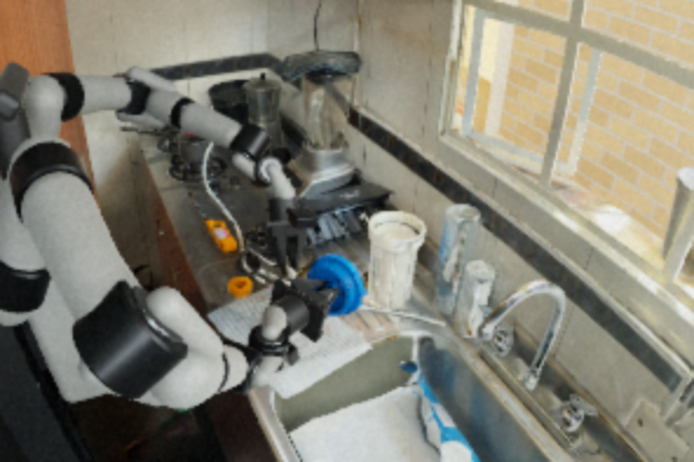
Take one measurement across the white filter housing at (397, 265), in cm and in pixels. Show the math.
Actual span ≈ 20.2 cm
Edges: (397, 211), (397, 309)
Span in the image = 309 - 211 = 98 px
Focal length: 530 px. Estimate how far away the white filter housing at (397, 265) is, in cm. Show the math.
Distance from the camera = focal length × actual span / span in the image = 530 × 20.2 / 98 = 109.2 cm
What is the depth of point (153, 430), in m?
1.92
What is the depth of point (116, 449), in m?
1.84
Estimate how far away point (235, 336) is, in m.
1.03
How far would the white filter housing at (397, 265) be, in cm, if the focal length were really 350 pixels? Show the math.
Distance from the camera = focal length × actual span / span in the image = 350 × 20.2 / 98 = 72.1 cm
